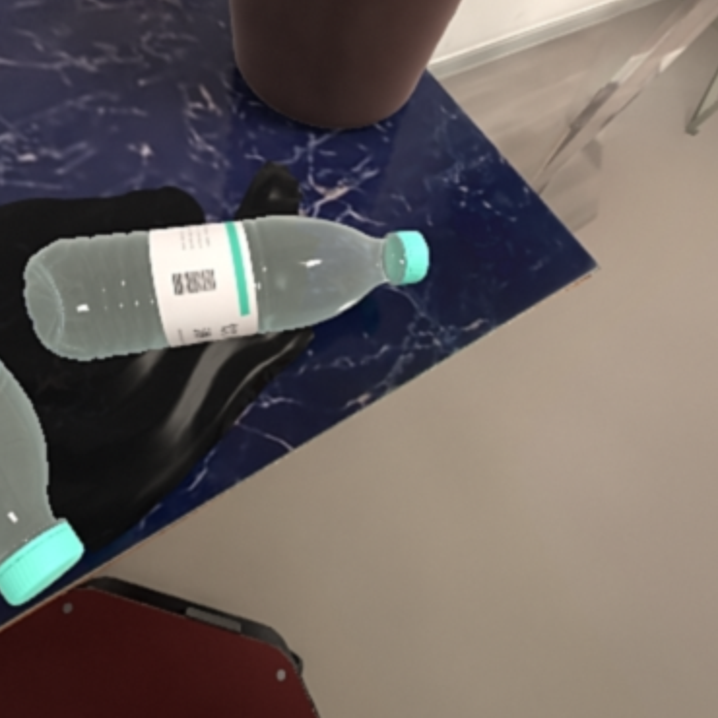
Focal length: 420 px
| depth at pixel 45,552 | 15.1 centimeters |
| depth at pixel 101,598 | 54.6 centimeters |
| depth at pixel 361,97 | 30.0 centimeters |
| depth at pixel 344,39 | 25.2 centimeters |
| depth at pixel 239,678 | 57.7 centimeters |
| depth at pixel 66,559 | 15.6 centimeters |
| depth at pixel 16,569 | 14.4 centimeters |
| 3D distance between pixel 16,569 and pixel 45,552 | 1.1 centimeters |
